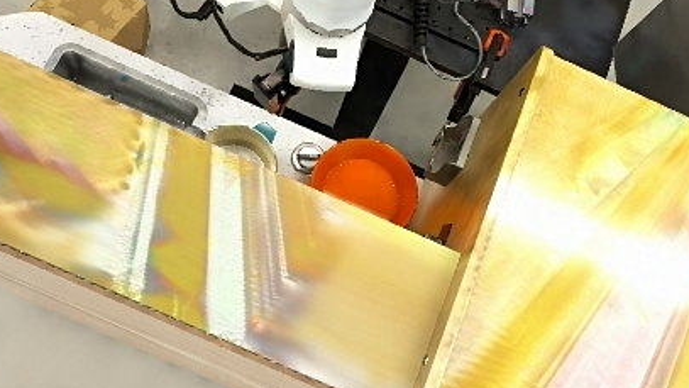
### Quick one: depth of the spot at pixel (x=371, y=221)?
Approximately 0.694 metres.

### Please tell me whether the spot at pixel (x=180, y=48) or the spot at pixel (x=249, y=131) is farther from the camera.
The spot at pixel (x=180, y=48).

### camera to the spot at pixel (x=22, y=199) distance pls
Approximately 0.647 metres.

### How far does the spot at pixel (x=385, y=338) lie from the point of view of this shot?
Approximately 0.665 metres.

### Quick sanity check: the spot at pixel (x=672, y=55) more than 0.7 metres out from the camera? Reply YES or NO.
YES.

